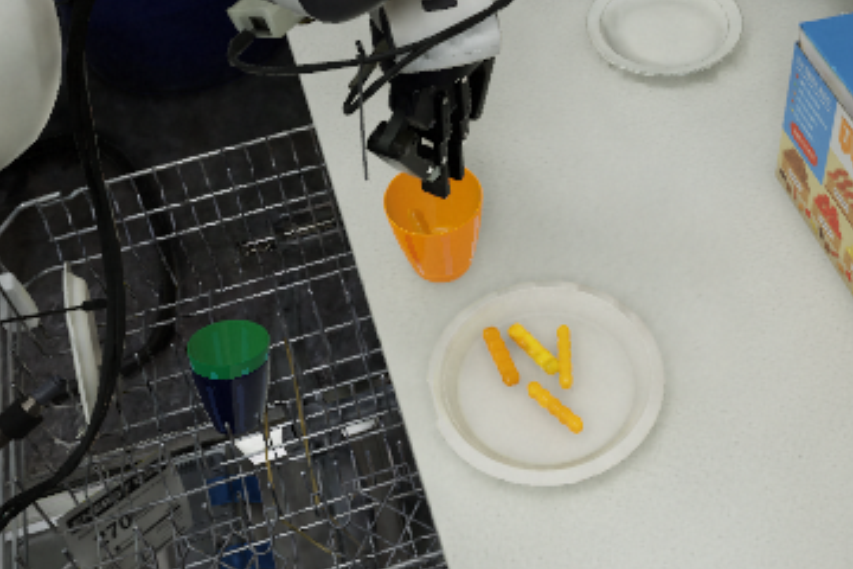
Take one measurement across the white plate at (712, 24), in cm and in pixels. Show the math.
True size: about 15.3 cm
Edge pixels: (585, 23), (743, 23)
Apparent size = 743 - 585 = 158 px
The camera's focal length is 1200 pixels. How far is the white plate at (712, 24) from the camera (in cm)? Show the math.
Depth = focal length * true size / apparent size = 1200 * 15.3 / 158 = 116.2 cm
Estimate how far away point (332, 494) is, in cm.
119.6
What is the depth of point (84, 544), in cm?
127.5
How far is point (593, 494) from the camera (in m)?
0.84
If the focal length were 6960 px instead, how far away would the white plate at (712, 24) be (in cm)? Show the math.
Depth = focal length * true size / apparent size = 6960 * 15.3 / 158 = 674.0 cm
